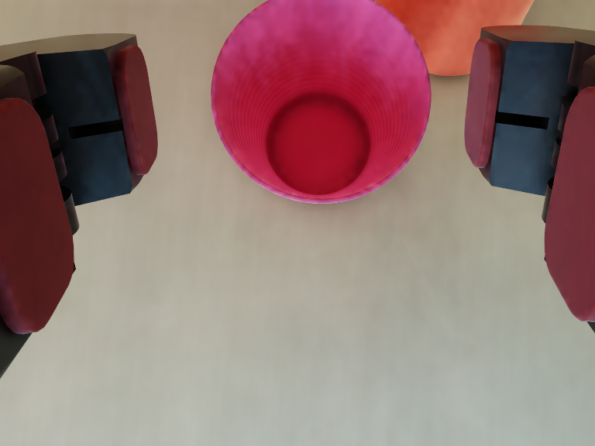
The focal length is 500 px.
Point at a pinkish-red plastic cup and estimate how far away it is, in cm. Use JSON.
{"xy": [287, 84], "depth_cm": 23.4}
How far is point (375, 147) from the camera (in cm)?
23.9
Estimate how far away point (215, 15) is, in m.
0.260
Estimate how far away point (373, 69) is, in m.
0.210
